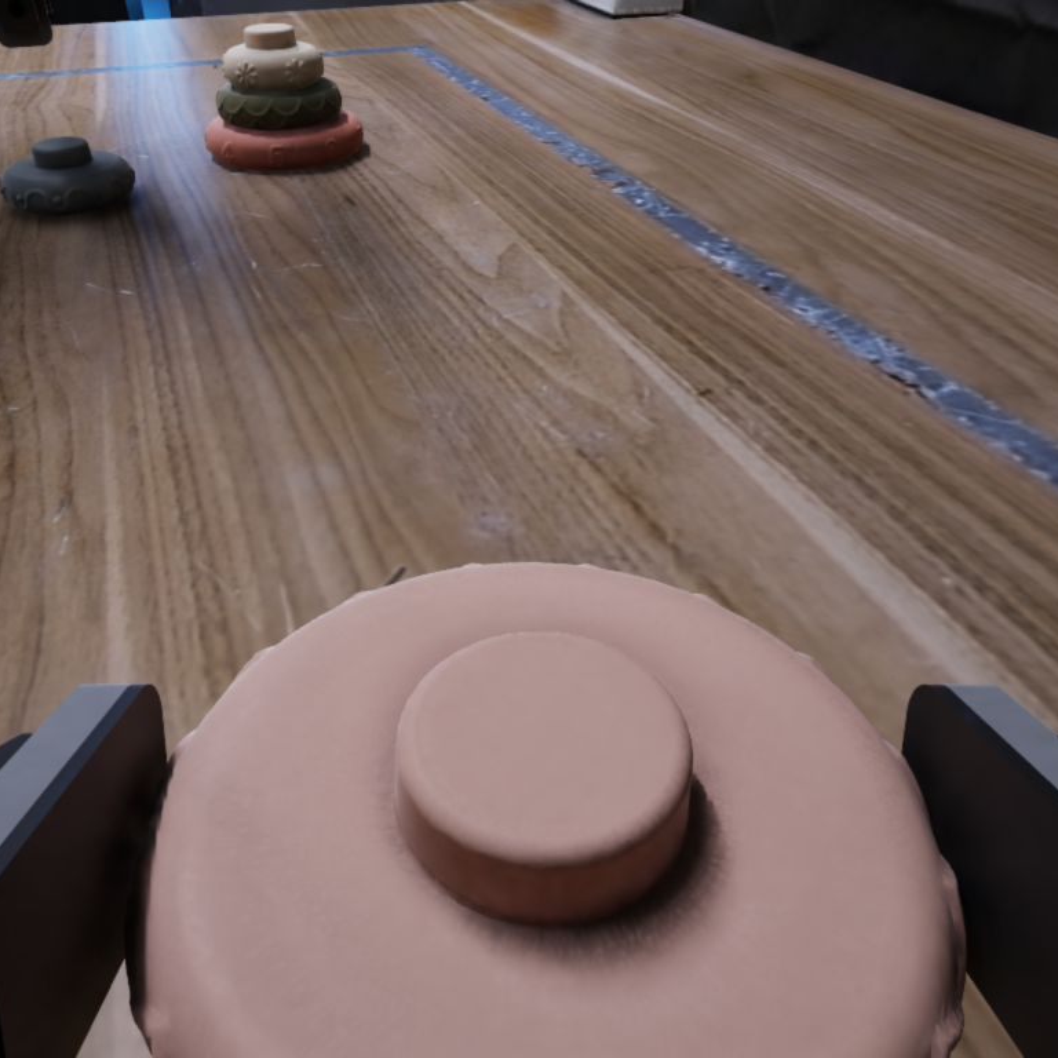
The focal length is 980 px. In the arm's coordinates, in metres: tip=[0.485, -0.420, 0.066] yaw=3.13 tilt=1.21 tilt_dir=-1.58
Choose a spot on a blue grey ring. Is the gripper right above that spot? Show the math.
Blue grey ring: pixel (86, 179)
Where the gripper would land: (524, 1004)
Error right in the image ≈ -0.189 m
Error up in the image ≈ 0.394 m
Image right, in the arm's axes = (cos(yaw), sin(yaw)) = (cos(3.13), sin(3.13)) = (-1.000, 0.012)
Image up, in the arm's axes = (-sin(yaw), cos(yaw)) = (-0.012, -1.000)
Move = error right × image right + error up × image up = -0.189 × (-1.000, 0.012) + 0.394 × (-0.012, -1.000) = (0.184, -0.396) m
Goal = tip + move = (0.485, -0.420) + (0.184, -0.396) = (0.669, -0.816) m
Distance to move = √(0.184² + (-0.396)²) = 0.437 m
Lined up (within 0.02 m)? 0.437 ≥ 0.02, so no
